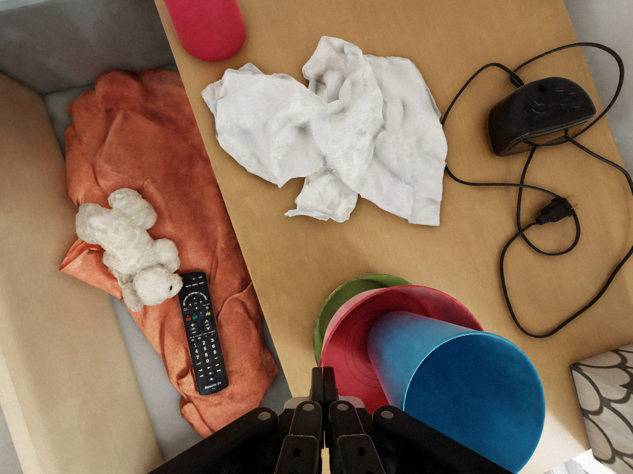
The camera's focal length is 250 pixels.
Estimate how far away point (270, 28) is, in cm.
28.4
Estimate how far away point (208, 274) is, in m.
0.461
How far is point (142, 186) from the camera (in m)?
0.423
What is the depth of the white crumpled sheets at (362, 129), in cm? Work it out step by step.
Real size ≈ 24.8 cm
Endpoints: (215, 125), (443, 132)
Size in the image = sqrt((443 - 215)^2 + (132 - 125)^2) = 228 px
Depth = focal length * real size / size in the image = 250 * 24.8 / 228 = 27.2 cm
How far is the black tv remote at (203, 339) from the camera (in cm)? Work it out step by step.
Real size ≈ 21.5 cm
Endpoints: (189, 272), (215, 393)
Size in the image = sqrt((215 - 189)^2 + (393 - 272)^2) = 124 px
Depth = focal length * real size / size in the image = 250 * 21.5 / 124 = 43.3 cm
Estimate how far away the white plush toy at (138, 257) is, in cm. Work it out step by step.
Real size ≈ 15.6 cm
Endpoints: (107, 208), (165, 299)
Size in the image = sqrt((165 - 107)^2 + (299 - 208)^2) = 108 px
Depth = focal length * real size / size in the image = 250 * 15.6 / 108 = 36.1 cm
